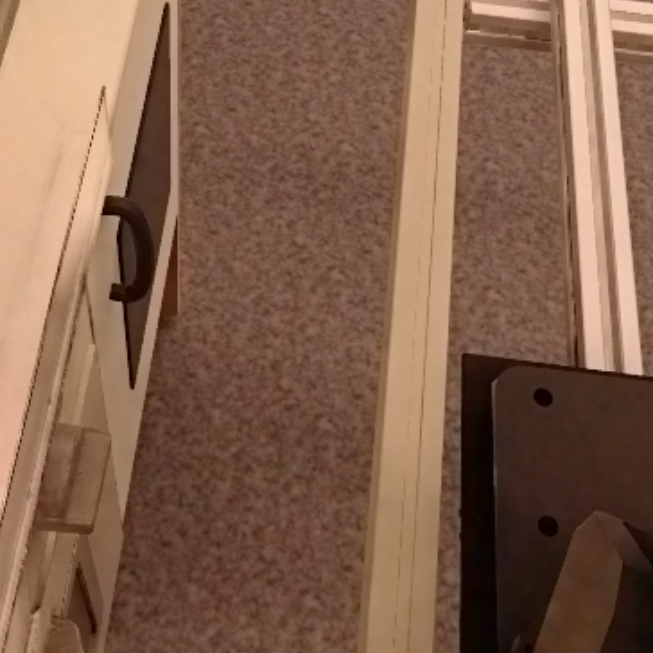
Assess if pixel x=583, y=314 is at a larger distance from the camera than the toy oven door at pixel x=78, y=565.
no

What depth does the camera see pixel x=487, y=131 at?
about 1.227 meters

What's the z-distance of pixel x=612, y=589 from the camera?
about 0.210 meters

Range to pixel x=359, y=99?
about 1.227 meters

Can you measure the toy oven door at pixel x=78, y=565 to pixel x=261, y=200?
about 0.661 meters

